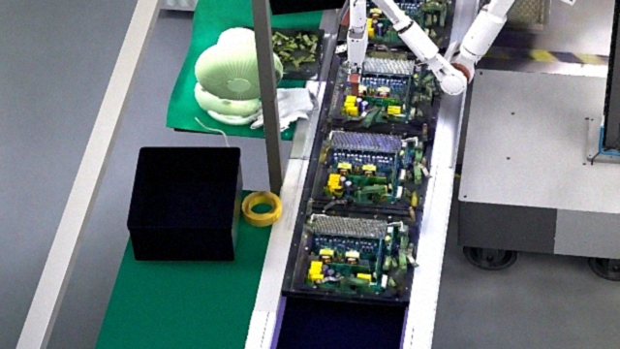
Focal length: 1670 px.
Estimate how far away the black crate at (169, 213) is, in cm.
419.0
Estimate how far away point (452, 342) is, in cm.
488.1
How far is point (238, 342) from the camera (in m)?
3.931
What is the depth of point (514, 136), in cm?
490.4
